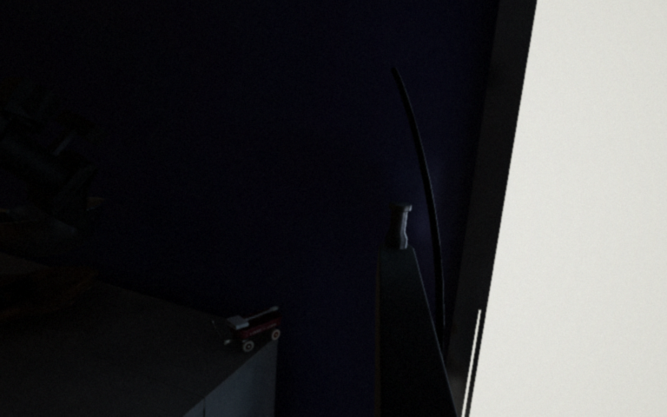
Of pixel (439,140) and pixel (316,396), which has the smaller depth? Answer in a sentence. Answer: Pixel (439,140) is closer to the camera.
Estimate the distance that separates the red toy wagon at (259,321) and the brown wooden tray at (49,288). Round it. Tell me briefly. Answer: Somewhere around 18 inches.
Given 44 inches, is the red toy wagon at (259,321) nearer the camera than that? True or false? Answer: True
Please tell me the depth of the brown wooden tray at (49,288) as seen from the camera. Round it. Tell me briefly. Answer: Depth: 36 inches.
